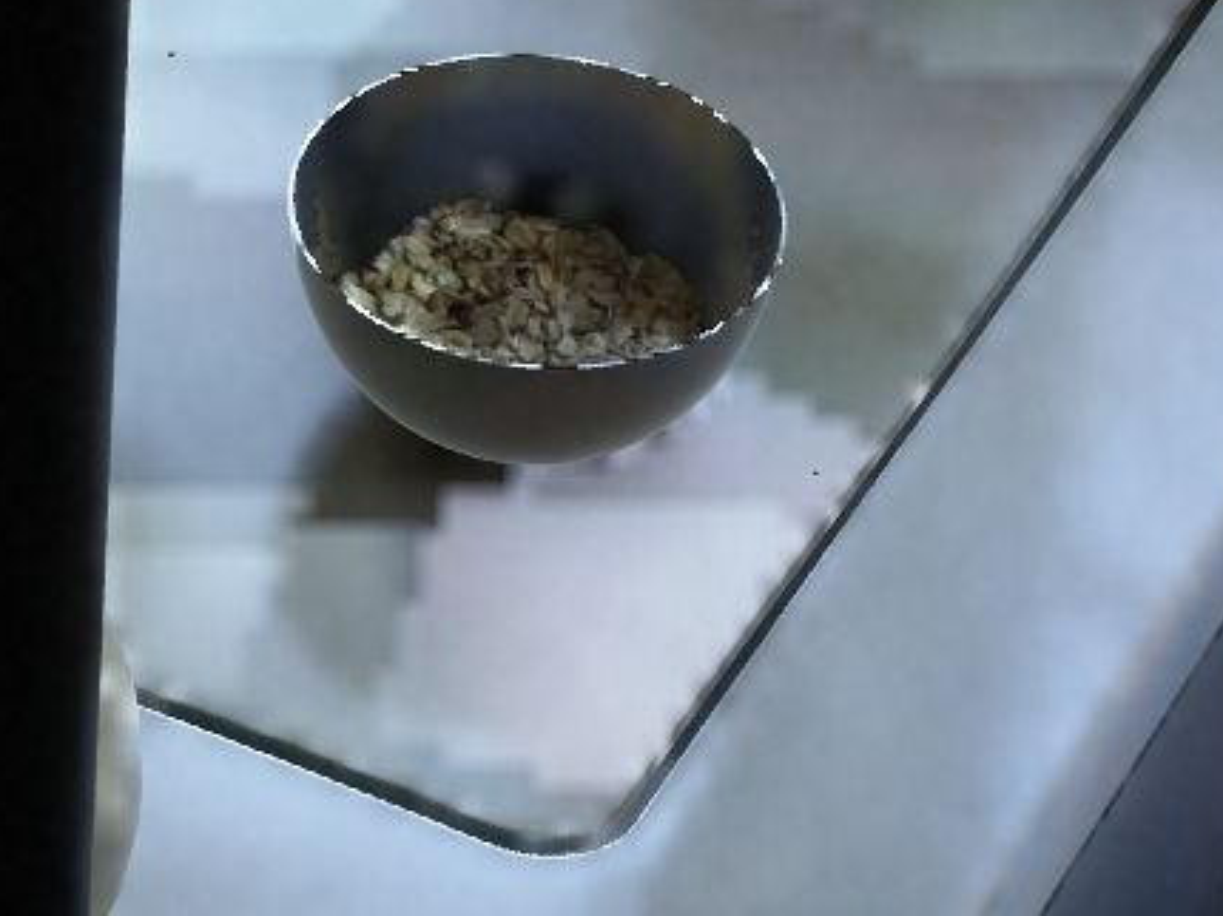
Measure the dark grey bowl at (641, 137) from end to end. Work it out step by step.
Real size ≈ 12.2 cm
Opposite edges: (295, 260), (782, 260)
Apparent size = 782 - 295 = 487 px
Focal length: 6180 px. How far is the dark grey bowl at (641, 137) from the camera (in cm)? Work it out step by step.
Depth = focal length · real size / apparent size = 6180 · 12.2 / 487 = 154.8 cm
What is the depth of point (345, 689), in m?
1.45
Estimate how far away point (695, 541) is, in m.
1.50
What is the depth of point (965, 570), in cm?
150.1
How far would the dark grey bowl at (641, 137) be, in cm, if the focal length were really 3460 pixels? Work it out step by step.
Depth = focal length · real size / apparent size = 3460 · 12.2 / 487 = 86.7 cm
